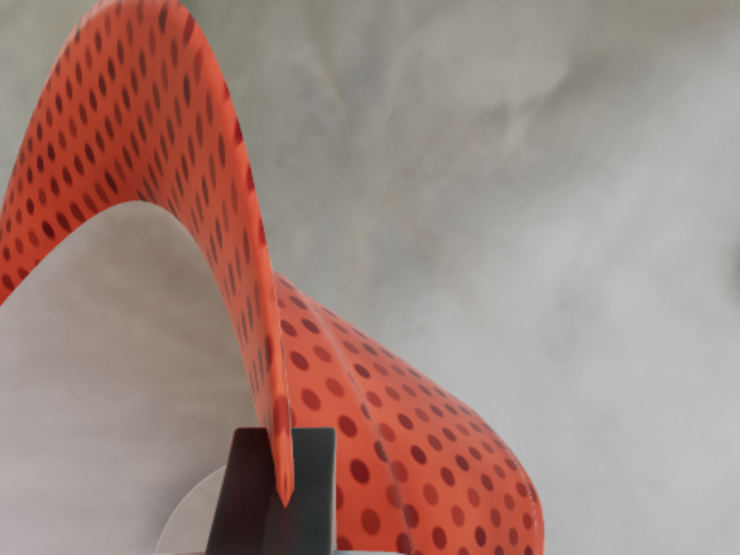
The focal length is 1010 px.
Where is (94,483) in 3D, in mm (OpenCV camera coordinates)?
(-87, 65, 317)

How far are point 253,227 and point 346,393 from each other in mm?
59

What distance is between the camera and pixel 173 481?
1.045 ft

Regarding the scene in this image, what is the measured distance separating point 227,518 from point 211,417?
0.667ft

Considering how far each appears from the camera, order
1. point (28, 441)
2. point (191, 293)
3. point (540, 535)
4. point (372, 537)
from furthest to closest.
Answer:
1. point (28, 441)
2. point (191, 293)
3. point (540, 535)
4. point (372, 537)

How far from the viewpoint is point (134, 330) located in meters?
0.278

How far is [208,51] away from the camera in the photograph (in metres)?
0.142

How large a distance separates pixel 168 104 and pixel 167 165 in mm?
15

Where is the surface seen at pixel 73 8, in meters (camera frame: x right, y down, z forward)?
(-0.137, -0.124, 0.464)

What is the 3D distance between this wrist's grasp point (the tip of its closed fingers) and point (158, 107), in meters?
0.076

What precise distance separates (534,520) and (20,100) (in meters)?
0.356

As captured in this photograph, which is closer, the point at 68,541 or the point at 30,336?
the point at 30,336

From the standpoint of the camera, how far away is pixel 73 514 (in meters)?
0.318

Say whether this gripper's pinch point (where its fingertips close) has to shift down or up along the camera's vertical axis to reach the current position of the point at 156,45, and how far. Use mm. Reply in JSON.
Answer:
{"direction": "up", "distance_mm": 67}

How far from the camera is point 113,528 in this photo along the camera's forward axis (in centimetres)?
32.0

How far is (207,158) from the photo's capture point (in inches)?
5.76

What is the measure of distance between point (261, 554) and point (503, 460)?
11.9 cm

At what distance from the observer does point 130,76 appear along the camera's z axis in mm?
187

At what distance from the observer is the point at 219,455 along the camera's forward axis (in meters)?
0.313

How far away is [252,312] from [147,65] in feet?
0.221

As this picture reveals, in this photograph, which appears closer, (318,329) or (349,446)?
(349,446)

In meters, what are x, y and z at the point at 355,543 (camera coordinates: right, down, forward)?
(-0.002, 0.040, 0.153)

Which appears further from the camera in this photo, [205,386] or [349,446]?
[205,386]

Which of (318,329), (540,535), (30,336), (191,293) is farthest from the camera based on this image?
(30,336)

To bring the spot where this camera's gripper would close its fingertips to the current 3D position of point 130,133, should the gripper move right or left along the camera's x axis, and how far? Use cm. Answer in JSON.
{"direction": "left", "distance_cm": 3.6}

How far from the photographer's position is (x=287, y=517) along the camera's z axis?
105mm

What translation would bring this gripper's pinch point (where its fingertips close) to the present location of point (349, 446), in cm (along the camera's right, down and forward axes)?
(0.7, -0.1, 3.2)
